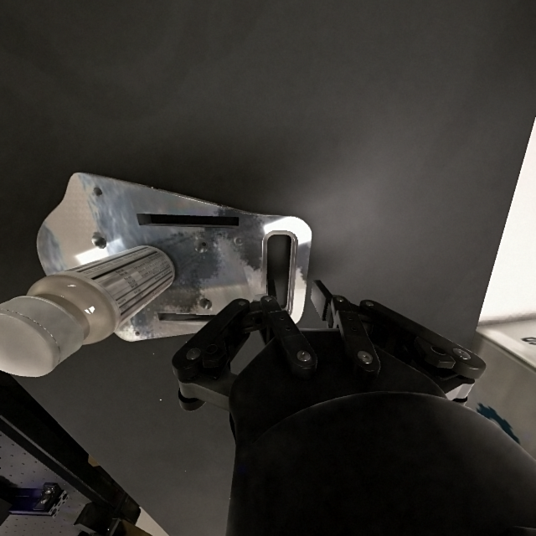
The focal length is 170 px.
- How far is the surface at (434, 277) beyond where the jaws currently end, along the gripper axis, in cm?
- Approx. 3.0 cm.
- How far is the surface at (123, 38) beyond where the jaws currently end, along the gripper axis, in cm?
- Approx. 3.7 cm.
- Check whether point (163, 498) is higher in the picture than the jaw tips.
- No.
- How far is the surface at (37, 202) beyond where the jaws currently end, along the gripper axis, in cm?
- Approx. 4.3 cm.
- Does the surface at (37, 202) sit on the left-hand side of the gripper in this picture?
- Yes
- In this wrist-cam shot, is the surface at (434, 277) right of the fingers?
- Yes
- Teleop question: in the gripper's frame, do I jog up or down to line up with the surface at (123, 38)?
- Shift up.
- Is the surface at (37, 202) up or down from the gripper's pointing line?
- Go up.
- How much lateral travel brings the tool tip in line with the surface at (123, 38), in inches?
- My estimate is 5.4 in to the left.
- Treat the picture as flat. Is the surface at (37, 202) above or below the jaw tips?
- The surface at (37, 202) appears above the jaw tips in the picture.
